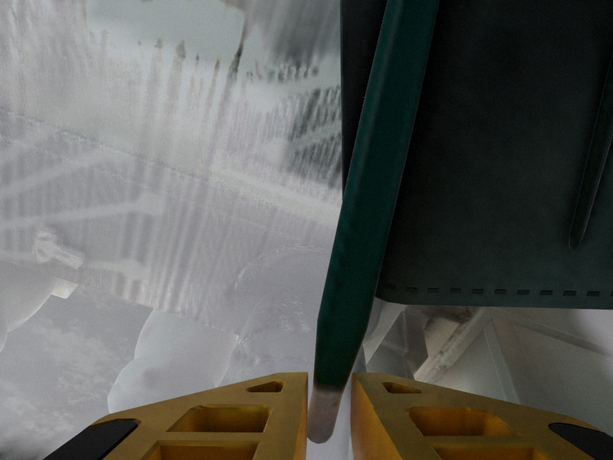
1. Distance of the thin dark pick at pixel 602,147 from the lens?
about 2.5 inches
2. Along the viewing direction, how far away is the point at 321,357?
about 3.0 inches
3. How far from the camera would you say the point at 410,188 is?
about 2.8 inches
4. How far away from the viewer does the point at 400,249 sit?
about 3.0 inches
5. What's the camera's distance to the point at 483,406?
about 2.5 inches
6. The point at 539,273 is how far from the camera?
about 3.0 inches
